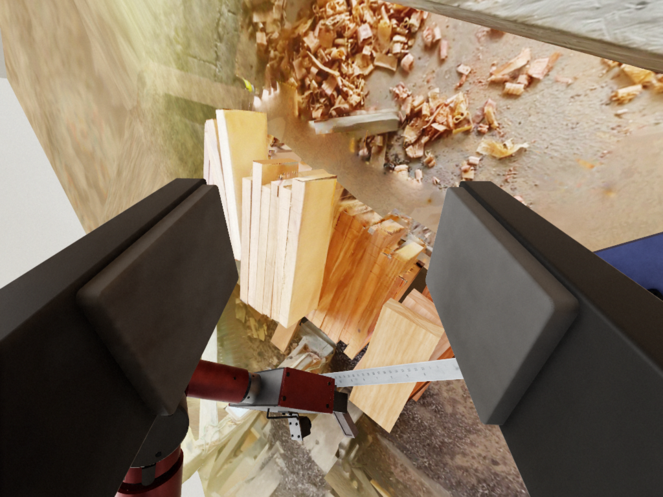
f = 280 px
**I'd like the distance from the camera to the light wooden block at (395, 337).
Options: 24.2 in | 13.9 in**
13.9 in

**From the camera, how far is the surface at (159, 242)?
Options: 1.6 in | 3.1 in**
1.6 in

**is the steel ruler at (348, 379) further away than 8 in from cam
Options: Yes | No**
Yes

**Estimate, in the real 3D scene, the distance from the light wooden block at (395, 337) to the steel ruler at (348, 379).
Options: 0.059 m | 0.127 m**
0.127 m

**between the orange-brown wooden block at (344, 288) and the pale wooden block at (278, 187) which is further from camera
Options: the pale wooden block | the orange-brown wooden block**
the orange-brown wooden block

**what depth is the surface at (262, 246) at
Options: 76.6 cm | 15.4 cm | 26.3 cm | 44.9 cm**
44.9 cm

